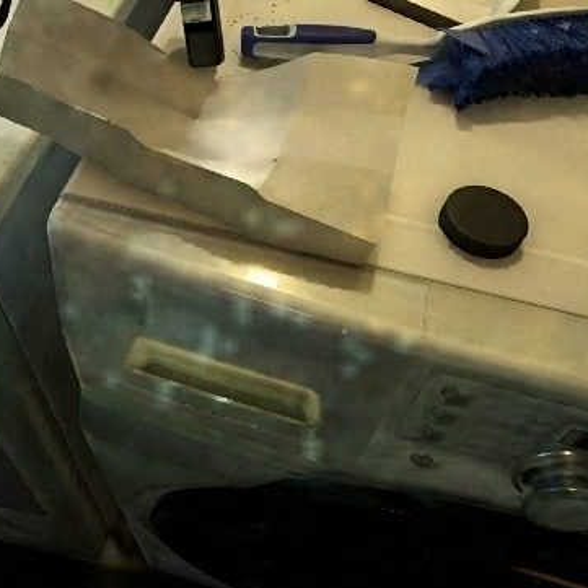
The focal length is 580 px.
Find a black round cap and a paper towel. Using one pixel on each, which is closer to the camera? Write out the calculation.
Black round cap: pixel (505, 225), depth ≈ 34.7 cm
Paper towel: pixel (341, 209), depth ≈ 31.4 cm
Depths: 31.4 < 34.7
Answer: paper towel
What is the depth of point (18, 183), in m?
0.474
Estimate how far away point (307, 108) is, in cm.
34.5
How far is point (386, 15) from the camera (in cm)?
49.3
